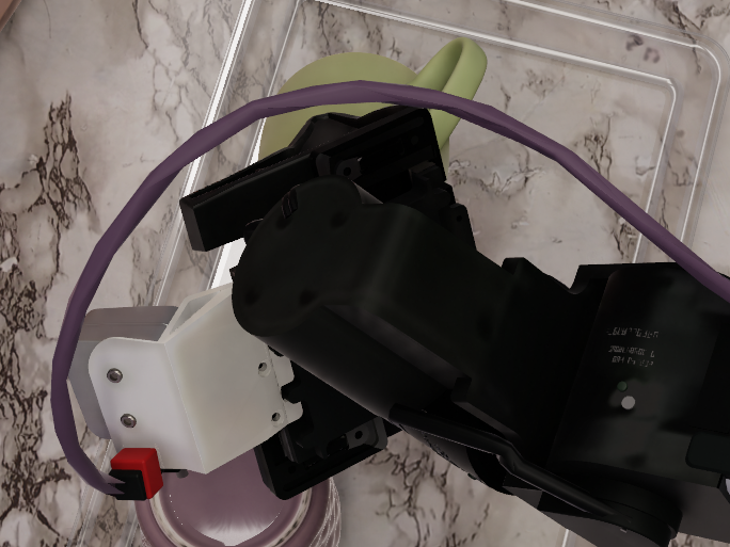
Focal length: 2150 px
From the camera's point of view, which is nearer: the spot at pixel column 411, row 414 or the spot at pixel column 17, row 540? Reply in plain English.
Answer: The spot at pixel column 411, row 414 is closest.
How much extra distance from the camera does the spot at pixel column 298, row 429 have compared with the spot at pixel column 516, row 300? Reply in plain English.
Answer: Around 12.3 cm deeper.
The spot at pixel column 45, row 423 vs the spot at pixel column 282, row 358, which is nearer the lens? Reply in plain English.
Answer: It looks like the spot at pixel column 282, row 358 is nearer.
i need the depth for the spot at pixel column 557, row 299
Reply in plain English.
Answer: Depth: 68.1 cm.
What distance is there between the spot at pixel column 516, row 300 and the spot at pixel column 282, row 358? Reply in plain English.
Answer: It comes to 13.3 cm.
